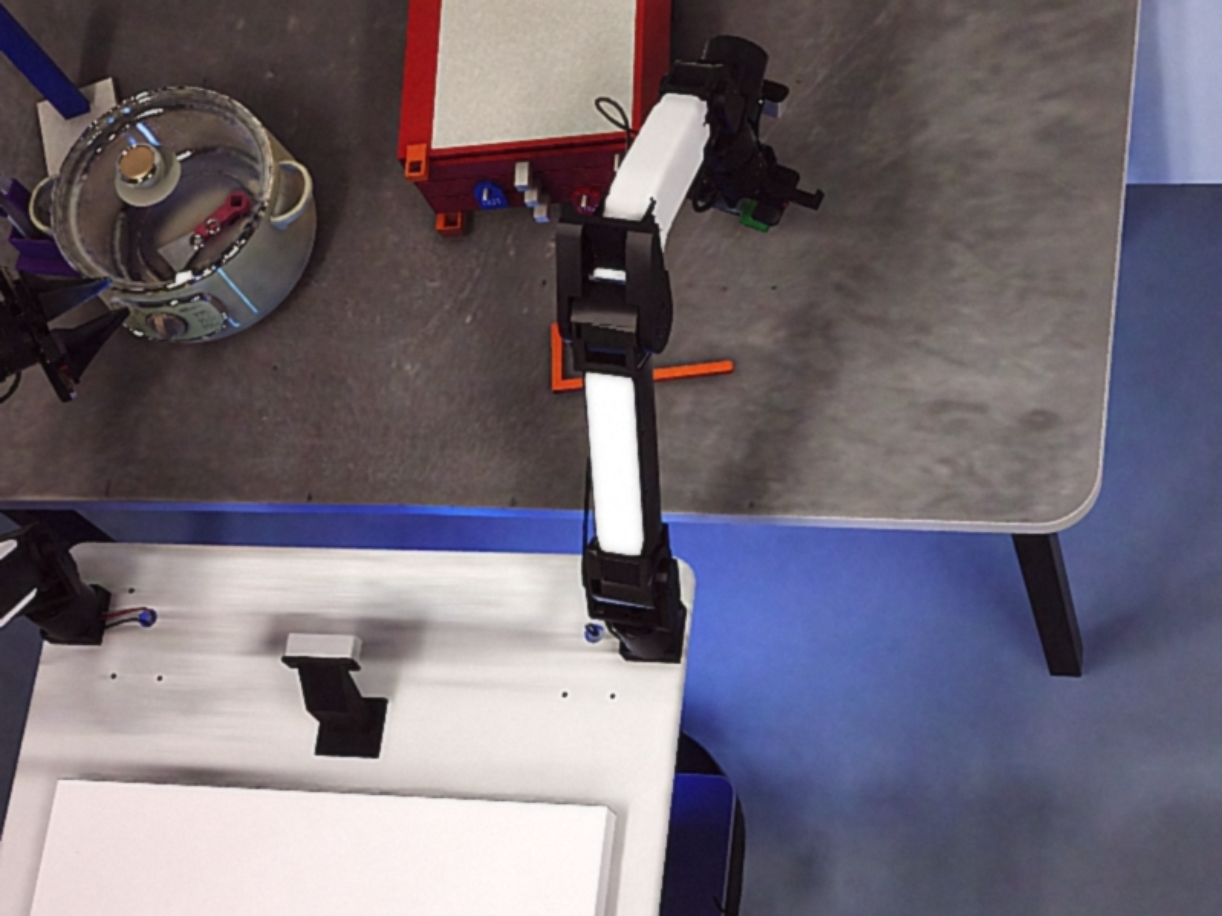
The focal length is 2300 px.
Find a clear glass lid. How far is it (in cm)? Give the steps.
Position in the image: (164, 170)
Opposite edges: (56, 241), (264, 138)
Span in pixels = sqrt((264 - 56)^2 + (241 - 138)^2) = 232 px
True span ≈ 23.6 cm
Distance = focal length * true span / span in pixels = 2300 * 23.6 / 232 = 234.0 cm
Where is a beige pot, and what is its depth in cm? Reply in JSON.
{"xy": [202, 315], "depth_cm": 234.4}
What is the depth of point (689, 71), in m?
2.073
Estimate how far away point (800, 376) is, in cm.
228.9
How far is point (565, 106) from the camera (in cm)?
229.8
